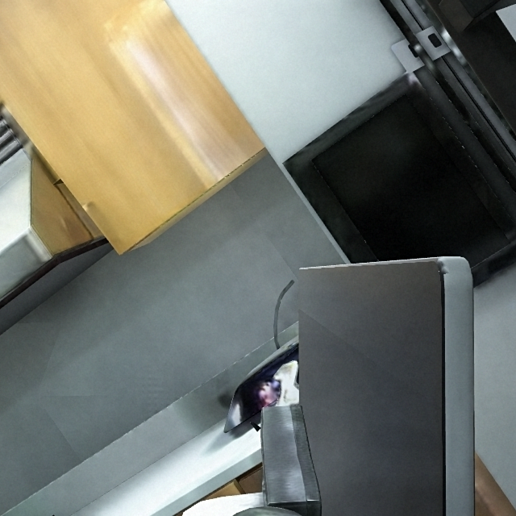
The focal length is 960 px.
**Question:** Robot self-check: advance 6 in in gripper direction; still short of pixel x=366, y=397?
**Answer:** no

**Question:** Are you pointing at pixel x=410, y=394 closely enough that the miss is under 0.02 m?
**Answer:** yes

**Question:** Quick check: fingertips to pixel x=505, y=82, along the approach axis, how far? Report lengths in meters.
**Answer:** Close to 0.393 m.

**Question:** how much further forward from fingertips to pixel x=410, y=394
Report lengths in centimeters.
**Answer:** That'd be 0.9 cm.

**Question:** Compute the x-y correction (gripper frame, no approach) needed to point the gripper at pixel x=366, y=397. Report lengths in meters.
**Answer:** It's 0.002 m to the left and 0.018 m down in the gripper's frame.

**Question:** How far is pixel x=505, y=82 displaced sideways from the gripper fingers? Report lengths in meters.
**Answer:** Best guess: 0.118 m to the right.

